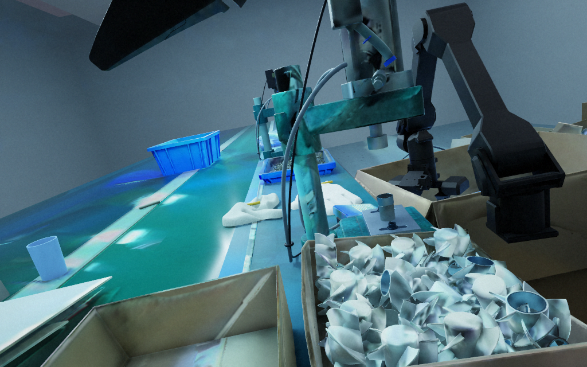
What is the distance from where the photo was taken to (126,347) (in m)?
0.360

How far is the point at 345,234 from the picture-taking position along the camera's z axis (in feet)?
1.568

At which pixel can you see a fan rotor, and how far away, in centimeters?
(327, 254), 33.9 centimeters

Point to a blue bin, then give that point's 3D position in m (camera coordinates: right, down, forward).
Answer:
(186, 160), at (-0.518, -0.110, 1.642)

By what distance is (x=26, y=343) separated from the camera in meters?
0.392

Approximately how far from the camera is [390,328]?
23.0 centimetres

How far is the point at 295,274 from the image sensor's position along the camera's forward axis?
0.475 metres

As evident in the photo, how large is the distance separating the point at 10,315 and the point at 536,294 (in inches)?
22.41

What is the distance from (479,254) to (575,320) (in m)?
0.118

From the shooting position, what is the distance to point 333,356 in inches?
8.27

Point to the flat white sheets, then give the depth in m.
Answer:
(45, 307), 0.434 m

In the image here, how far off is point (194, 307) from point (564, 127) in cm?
217.2

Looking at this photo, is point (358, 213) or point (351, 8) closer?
point (351, 8)

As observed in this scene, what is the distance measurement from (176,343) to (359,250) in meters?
0.218

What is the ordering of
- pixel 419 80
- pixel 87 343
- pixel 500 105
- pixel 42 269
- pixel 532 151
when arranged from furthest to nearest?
pixel 419 80 → pixel 42 269 → pixel 500 105 → pixel 532 151 → pixel 87 343

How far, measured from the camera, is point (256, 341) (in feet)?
1.130

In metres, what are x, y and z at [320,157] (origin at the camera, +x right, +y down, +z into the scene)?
(0.100, -0.096, 1.270)

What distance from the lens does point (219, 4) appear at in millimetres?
184

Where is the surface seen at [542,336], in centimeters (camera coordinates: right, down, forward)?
(15.3, 9.4, 20.8)

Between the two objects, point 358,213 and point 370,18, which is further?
point 358,213

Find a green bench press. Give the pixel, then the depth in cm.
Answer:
[367,93], 40.0 cm
